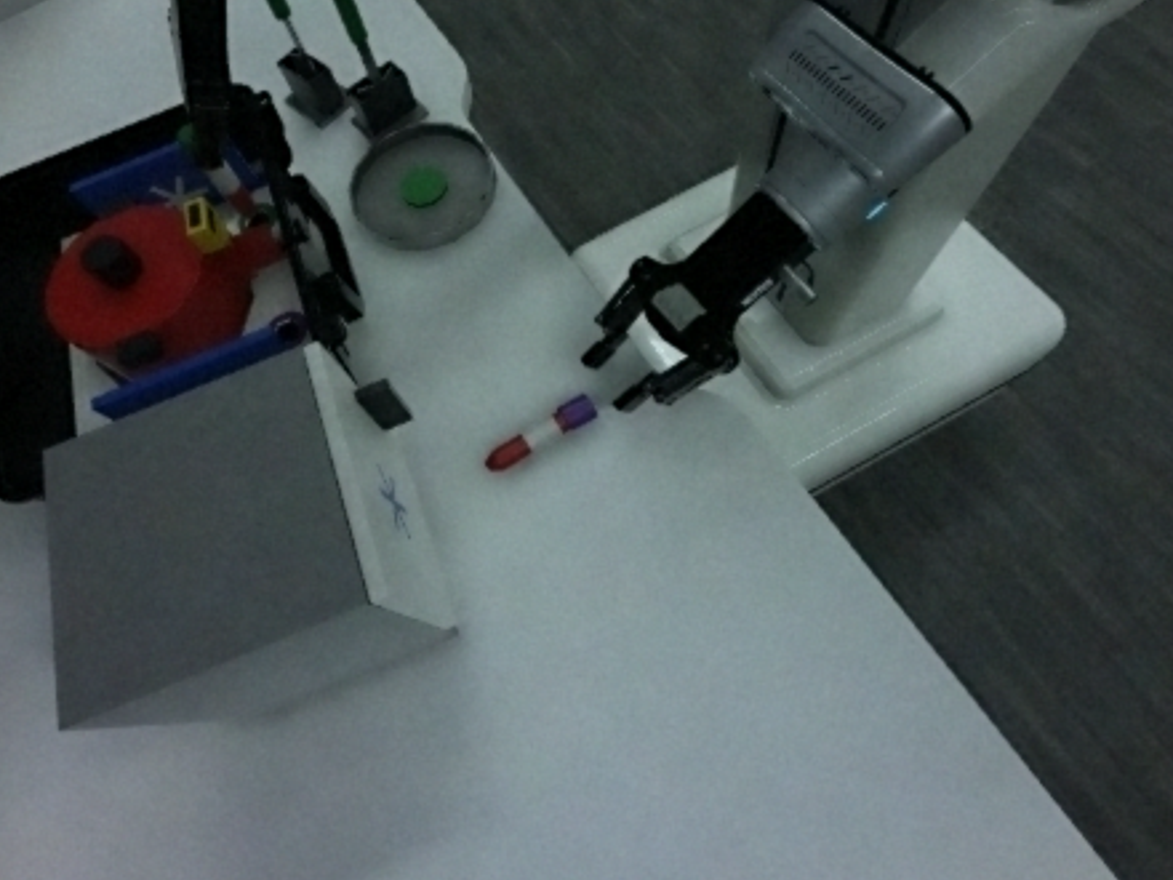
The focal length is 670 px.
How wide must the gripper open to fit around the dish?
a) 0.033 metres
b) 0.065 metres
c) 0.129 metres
c
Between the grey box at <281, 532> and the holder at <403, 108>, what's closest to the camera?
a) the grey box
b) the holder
a
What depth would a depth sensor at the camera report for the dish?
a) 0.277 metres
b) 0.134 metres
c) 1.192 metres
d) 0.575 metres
d
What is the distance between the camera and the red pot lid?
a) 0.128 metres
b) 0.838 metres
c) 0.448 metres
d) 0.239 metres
c
